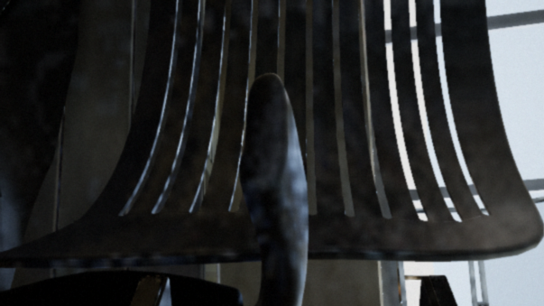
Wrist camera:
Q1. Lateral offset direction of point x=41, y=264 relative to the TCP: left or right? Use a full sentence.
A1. In this image, point x=41, y=264 sits on the gripper's left.

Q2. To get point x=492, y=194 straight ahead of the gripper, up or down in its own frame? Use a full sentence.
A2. For pointing at point x=492, y=194, the required vertical shift in the tool frame is down.

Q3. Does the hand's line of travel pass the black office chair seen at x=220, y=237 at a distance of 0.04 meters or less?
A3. no

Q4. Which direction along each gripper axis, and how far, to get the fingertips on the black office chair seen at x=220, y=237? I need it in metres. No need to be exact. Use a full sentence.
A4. Measured from the fingertips in gripper coordinates, the black office chair seen at x=220, y=237 lies 0.04 meters left, 0.07 meters down and 0.17 meters forward.

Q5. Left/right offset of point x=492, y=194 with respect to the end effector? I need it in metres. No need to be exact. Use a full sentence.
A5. The left/right gap between the gripper fingers and point x=492, y=194 measures 0.15 meters right.

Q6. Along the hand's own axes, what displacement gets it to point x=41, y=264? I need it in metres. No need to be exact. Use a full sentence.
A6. In gripper coordinates, the offset from the fingertips to point x=41, y=264 is 0.14 meters left, 0.08 meters down and 0.14 meters forward.

